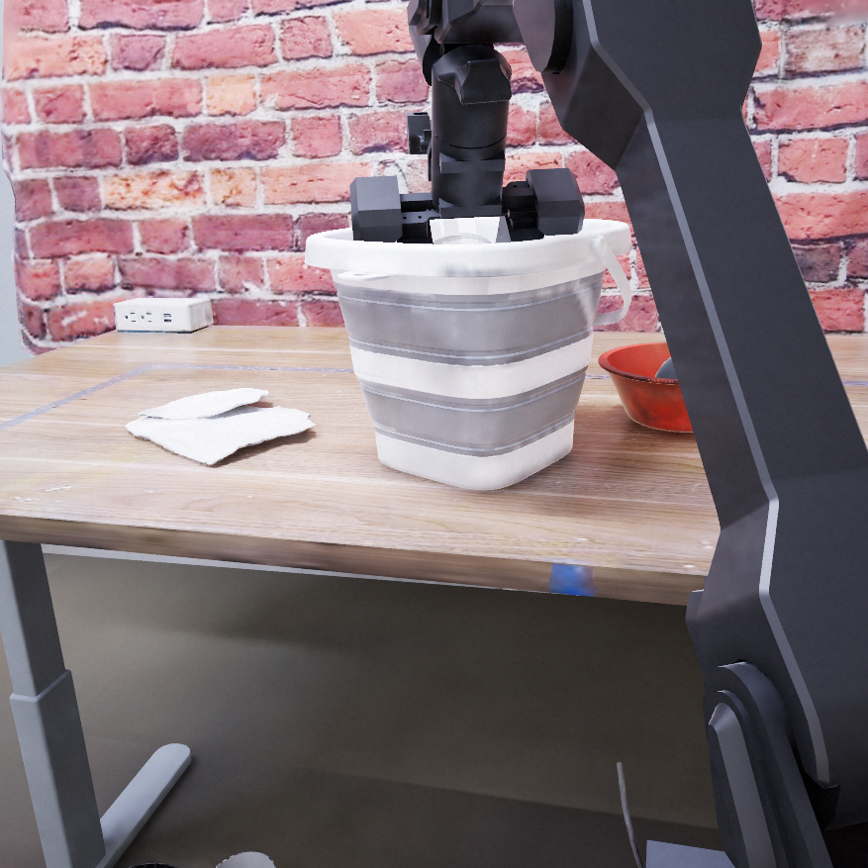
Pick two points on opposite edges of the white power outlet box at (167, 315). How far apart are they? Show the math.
Physical size: about 15.6 cm
Edges: (114, 315), (212, 315)
Size in the image = 212 - 114 = 98 px
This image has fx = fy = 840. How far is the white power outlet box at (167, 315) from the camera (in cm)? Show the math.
Distance = focal length * physical size / size in the image = 840 * 15.6 / 98 = 133.7 cm
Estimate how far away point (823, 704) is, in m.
0.212
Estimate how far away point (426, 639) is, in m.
2.035
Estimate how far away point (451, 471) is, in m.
0.685
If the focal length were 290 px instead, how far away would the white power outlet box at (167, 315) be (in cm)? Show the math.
Distance = focal length * physical size / size in the image = 290 * 15.6 / 98 = 46.2 cm
